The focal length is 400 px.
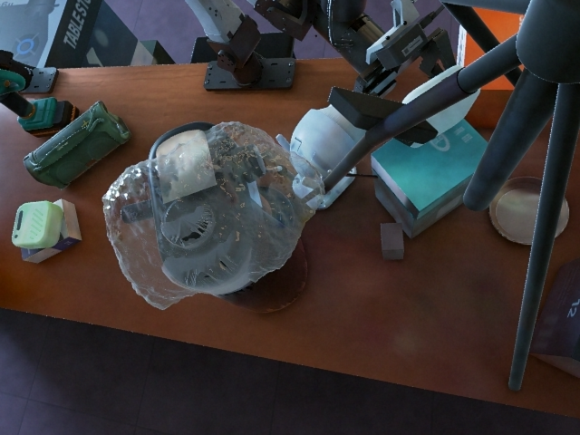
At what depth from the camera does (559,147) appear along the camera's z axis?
258mm

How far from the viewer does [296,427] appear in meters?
1.560

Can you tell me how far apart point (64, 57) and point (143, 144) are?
20.74 inches

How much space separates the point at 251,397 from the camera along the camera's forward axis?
1.635 meters

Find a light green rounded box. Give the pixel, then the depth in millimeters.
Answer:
(46, 230), 775 millimeters

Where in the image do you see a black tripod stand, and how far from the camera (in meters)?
(546,57), 0.211 meters

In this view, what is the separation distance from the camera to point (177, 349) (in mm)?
1773

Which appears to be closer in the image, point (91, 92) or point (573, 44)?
point (573, 44)

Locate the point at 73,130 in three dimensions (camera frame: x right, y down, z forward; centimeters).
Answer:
(-44.0, -17.8, 80.9)

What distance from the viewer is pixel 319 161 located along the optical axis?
58.4 centimetres

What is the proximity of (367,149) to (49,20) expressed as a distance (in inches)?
45.61

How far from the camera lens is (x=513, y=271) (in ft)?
2.034

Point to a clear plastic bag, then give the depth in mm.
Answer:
[174, 187], 441 mm

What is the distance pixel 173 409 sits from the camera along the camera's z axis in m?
1.701

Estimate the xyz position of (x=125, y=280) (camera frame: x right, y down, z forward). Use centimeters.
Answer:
(-32.6, 12.5, 78.7)

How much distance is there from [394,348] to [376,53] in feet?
1.440

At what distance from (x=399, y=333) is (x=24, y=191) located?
2.871 ft

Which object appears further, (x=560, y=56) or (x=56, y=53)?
(x=56, y=53)

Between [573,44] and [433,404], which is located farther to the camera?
[433,404]

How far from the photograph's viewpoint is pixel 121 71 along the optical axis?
0.951 metres
